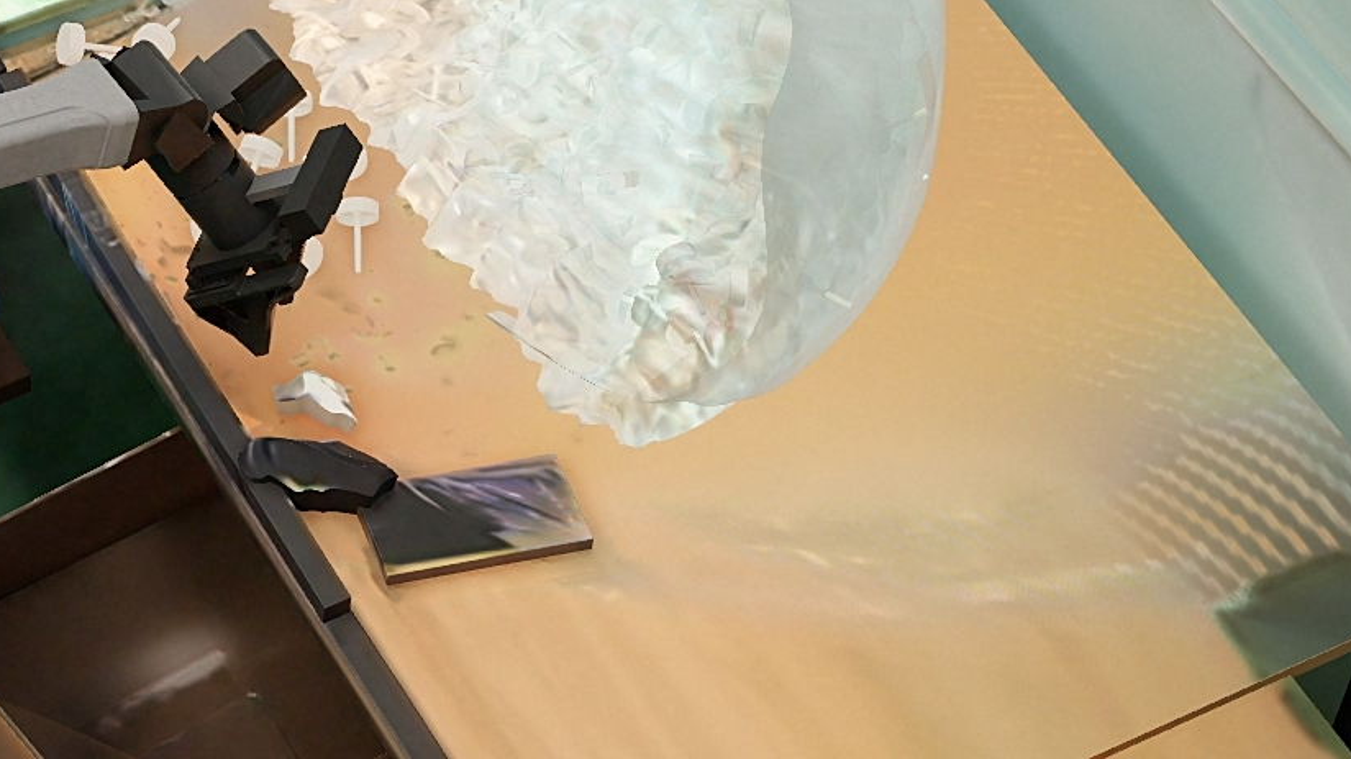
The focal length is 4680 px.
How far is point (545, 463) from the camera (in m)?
3.505
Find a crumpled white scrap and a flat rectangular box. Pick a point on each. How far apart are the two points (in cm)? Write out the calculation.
Crumpled white scrap: pixel (305, 397), depth ≈ 352.2 cm
Flat rectangular box: pixel (543, 520), depth ≈ 347.0 cm
Difference across the image ≈ 19.9 cm
Depth difference = 352.2 - 347.0 = 5.2 cm
Total distance = sqrt(difference across the image^2 + depth difference^2) = sqrt(19.9^2 + 5.2^2) = 20.6 cm
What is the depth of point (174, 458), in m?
3.644
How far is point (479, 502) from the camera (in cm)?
347.7
